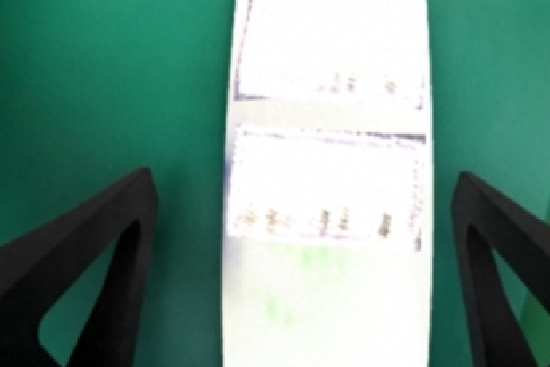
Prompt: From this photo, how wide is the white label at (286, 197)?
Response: ~3.3 cm

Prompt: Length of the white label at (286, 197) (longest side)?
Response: ~5.6 cm

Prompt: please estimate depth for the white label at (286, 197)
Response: ~12.7 cm

